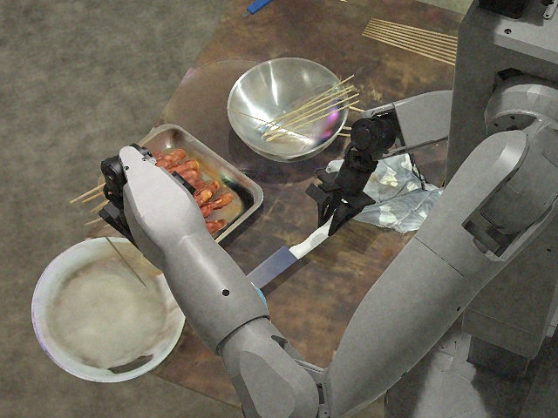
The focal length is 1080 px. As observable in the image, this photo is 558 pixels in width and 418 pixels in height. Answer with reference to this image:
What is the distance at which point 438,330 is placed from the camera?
4.644ft

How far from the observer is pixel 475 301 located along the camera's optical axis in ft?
6.63

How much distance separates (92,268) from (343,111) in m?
0.58

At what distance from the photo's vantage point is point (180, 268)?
4.988ft

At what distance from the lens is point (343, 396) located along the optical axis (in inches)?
55.82

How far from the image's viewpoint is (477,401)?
89.14 inches

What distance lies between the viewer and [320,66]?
219.2cm

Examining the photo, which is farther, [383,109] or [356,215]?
[356,215]

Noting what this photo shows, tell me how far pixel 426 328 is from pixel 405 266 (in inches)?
3.34

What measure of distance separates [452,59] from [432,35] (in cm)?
8.0

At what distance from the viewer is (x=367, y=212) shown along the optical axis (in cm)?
208.7

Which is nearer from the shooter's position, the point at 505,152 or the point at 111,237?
the point at 505,152

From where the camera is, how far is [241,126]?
218.7cm

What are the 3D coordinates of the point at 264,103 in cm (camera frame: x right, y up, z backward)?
(-3.0, 22.0, -224.3)

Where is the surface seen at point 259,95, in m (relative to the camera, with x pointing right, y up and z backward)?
(-0.041, 0.235, -2.232)

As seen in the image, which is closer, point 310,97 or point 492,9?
point 492,9

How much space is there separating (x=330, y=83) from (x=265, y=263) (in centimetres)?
41.6
